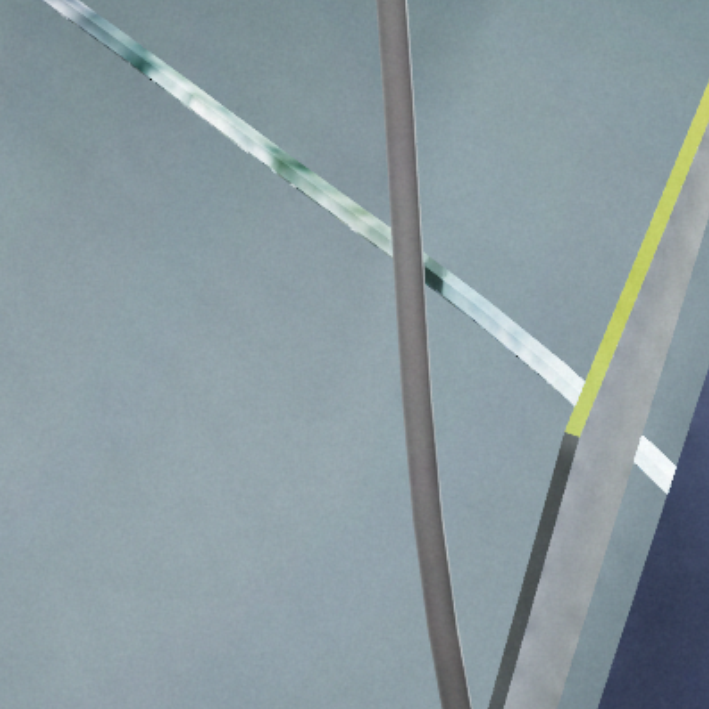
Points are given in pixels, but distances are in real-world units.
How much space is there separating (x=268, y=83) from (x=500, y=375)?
0.255ft

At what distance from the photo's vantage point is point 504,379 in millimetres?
700

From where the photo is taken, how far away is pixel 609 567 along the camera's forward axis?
677 mm

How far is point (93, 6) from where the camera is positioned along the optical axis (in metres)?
0.746

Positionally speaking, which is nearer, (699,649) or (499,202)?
(699,649)

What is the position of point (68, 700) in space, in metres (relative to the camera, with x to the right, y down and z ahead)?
(-0.047, 0.057, 0.654)

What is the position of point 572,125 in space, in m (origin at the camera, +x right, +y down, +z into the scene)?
(0.040, -0.042, 0.736)

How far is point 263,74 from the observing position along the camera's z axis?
2.424 feet

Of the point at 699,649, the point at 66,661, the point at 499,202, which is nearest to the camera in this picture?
the point at 699,649

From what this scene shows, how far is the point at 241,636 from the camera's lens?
66.4 cm

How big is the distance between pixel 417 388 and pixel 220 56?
158 millimetres

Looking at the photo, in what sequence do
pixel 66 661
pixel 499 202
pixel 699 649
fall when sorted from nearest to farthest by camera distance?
pixel 699 649
pixel 66 661
pixel 499 202

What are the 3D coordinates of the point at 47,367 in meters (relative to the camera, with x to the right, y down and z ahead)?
(-0.053, 0.002, 0.695)

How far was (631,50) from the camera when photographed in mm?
748

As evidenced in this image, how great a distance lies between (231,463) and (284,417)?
0.045 feet

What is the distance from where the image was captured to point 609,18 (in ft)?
2.470

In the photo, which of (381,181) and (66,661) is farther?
(381,181)

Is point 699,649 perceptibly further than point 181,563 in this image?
No

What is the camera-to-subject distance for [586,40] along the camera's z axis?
749mm

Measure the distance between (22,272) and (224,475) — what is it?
0.184ft

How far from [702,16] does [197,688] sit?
0.588ft

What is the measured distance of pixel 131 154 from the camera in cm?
72.5

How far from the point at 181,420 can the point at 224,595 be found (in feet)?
0.121
